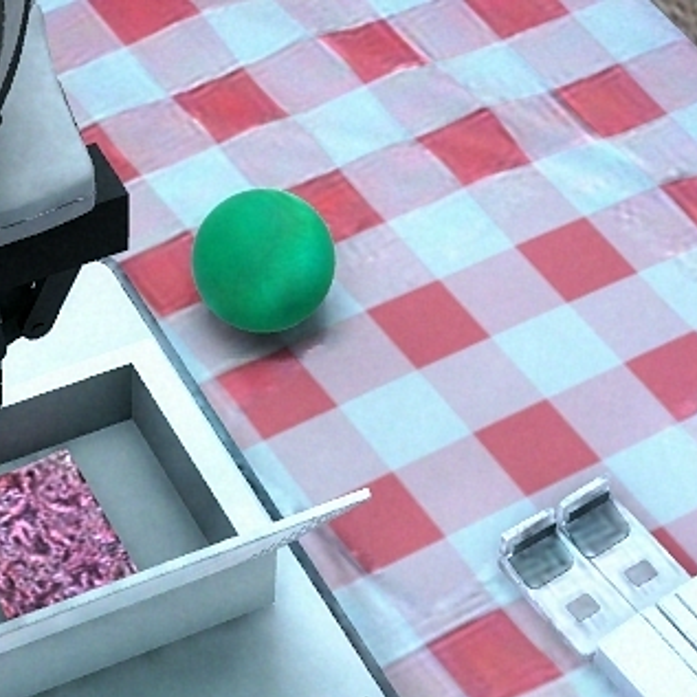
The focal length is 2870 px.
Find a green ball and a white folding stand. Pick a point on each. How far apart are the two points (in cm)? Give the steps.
Green ball: at (275, 238), depth ≈ 122.0 cm
White folding stand: at (638, 634), depth ≈ 114.5 cm
Difference across the image ≈ 21.7 cm
Depth difference = 122.0 - 114.5 = 7.5 cm
Distance = √(difference across the image² + depth difference²) = √(21.7² + 7.5²) = 23.0 cm
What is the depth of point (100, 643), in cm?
112.5
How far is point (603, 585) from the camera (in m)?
1.170
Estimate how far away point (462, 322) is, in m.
1.272
